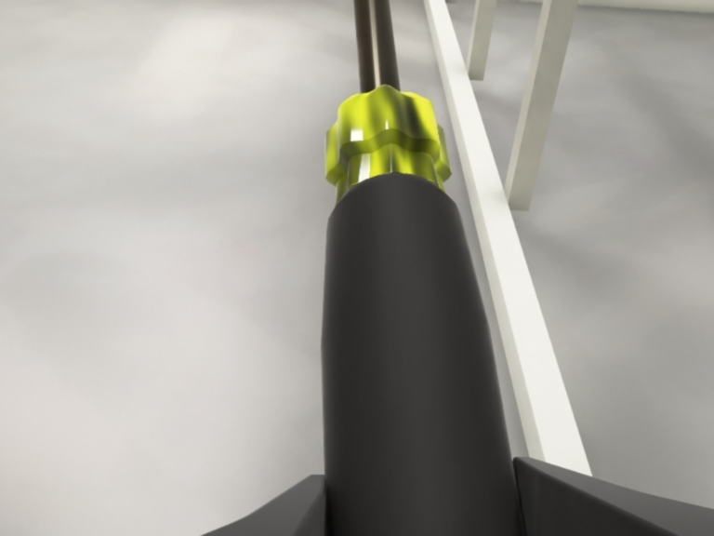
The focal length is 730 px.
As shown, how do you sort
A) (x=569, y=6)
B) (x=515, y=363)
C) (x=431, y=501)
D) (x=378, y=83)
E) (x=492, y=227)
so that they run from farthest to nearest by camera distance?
(x=492, y=227) > (x=569, y=6) > (x=515, y=363) > (x=378, y=83) > (x=431, y=501)

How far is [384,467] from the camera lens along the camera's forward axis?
98 mm

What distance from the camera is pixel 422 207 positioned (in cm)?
12.7

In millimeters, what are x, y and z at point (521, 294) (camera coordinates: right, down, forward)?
(53, 9, 236)

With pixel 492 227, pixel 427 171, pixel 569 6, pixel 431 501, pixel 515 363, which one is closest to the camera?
pixel 431 501

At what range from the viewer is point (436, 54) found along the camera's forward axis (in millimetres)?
433

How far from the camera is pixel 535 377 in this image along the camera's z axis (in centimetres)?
20.6

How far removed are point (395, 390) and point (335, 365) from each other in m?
0.01

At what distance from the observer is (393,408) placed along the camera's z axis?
10.2 centimetres

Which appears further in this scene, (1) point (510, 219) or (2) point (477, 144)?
(2) point (477, 144)

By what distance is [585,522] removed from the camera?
0.08 metres

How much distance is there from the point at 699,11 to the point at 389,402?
54.5cm

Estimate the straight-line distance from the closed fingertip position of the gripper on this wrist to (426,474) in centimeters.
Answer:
2.1

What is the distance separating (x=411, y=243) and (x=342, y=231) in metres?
0.01

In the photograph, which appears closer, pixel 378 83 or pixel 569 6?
pixel 378 83

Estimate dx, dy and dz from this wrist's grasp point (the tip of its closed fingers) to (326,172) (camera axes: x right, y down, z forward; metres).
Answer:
(-0.016, -0.056, 0.034)

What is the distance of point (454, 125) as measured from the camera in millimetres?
353

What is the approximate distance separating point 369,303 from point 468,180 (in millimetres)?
204

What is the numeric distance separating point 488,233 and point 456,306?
155 millimetres

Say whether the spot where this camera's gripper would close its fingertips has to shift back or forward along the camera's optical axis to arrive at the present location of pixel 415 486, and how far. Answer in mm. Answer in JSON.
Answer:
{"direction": "back", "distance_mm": 19}

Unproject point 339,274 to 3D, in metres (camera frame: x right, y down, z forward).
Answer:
(-0.003, 0.001, 0.123)

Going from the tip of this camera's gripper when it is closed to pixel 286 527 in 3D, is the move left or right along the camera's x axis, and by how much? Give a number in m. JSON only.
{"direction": "left", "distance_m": 0.017}

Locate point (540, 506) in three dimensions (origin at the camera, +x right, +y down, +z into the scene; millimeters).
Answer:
(24, 31, 95)

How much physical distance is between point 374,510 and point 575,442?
0.11 metres

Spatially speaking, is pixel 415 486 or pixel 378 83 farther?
pixel 378 83

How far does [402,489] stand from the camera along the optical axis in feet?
0.31

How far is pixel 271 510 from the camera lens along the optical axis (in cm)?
8.4
